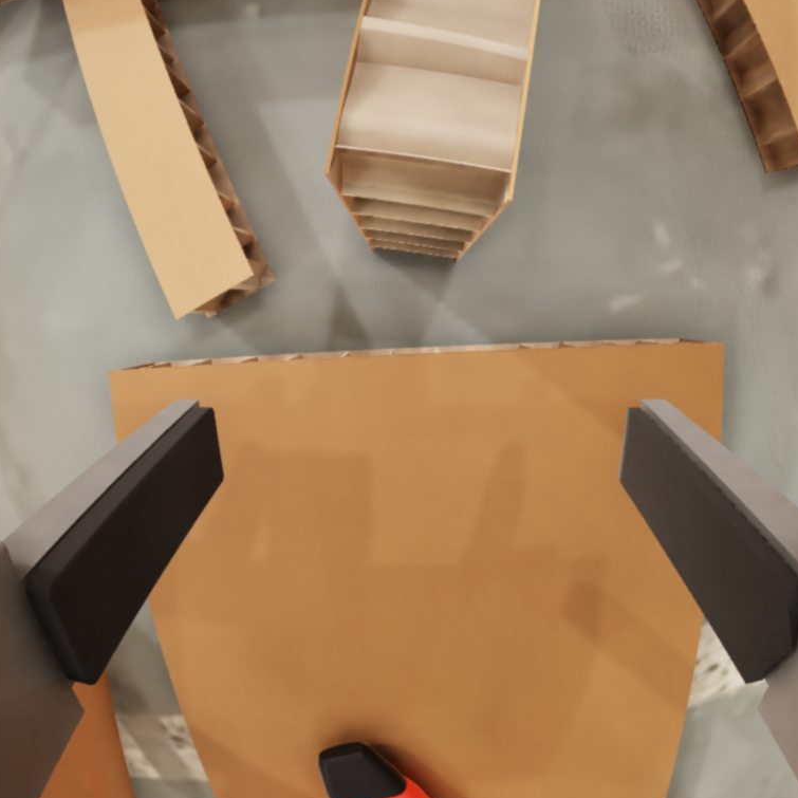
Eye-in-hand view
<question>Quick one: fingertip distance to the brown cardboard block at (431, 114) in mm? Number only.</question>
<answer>48</answer>
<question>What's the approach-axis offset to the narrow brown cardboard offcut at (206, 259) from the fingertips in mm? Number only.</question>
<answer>70</answer>
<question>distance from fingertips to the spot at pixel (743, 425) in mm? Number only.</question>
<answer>151</answer>
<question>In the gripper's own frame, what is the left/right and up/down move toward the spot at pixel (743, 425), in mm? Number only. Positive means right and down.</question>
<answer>[114, 38]</answer>
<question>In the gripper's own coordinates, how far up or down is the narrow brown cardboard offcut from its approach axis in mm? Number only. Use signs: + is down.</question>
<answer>-23</answer>
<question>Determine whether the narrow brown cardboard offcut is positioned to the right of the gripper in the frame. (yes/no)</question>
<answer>no</answer>
